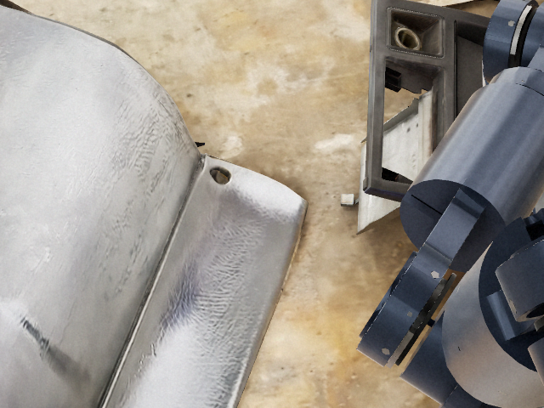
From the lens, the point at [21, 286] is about 145 centimetres away.
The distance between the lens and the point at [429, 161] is 115 centimetres.
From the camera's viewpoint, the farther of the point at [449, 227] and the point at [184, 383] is the point at [184, 383].
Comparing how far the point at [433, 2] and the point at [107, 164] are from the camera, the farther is the point at [433, 2].
